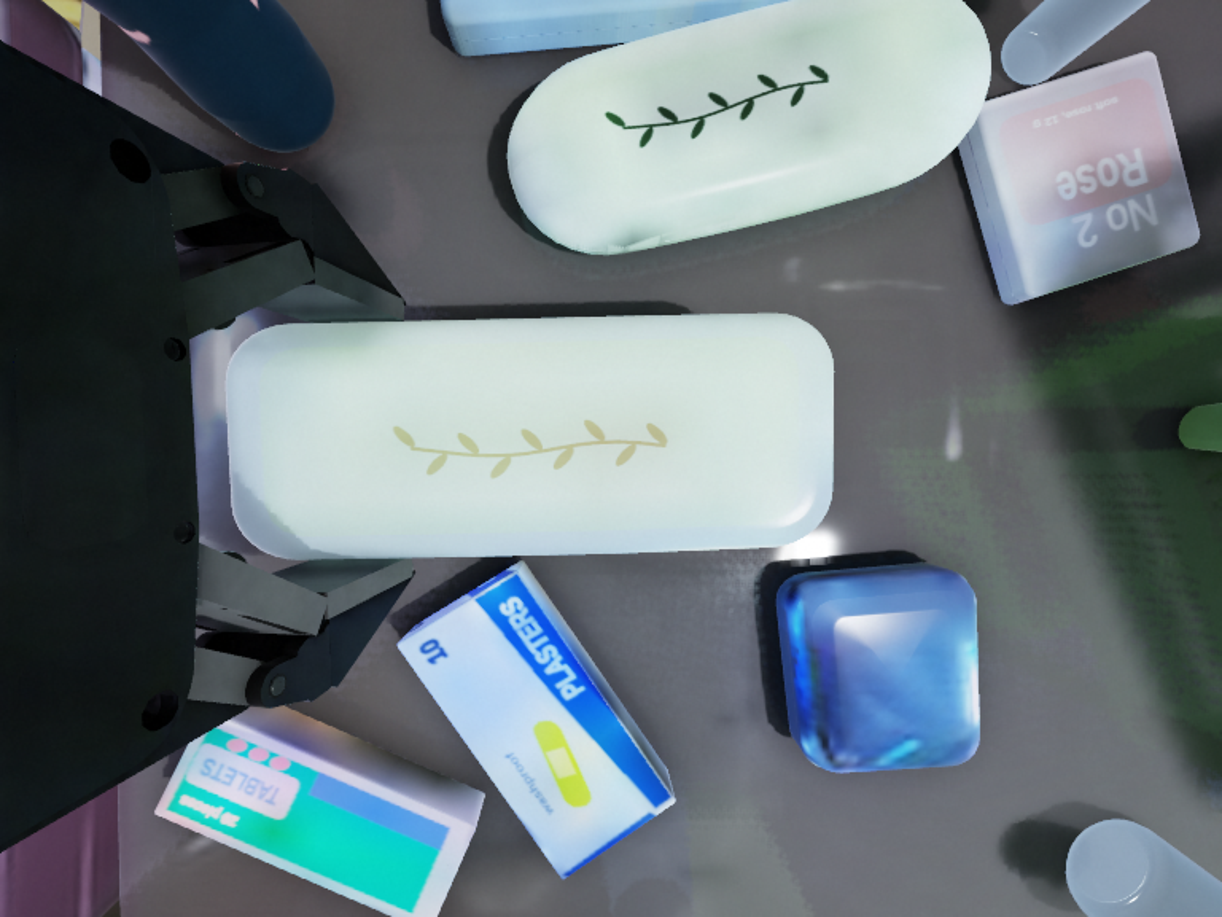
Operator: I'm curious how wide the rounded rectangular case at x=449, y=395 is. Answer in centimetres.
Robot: 6.3 cm
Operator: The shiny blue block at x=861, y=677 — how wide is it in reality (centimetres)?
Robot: 6.5 cm
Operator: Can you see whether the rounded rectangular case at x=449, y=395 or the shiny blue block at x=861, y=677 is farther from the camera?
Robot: The shiny blue block
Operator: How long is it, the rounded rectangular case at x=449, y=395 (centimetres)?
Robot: 15.8 cm
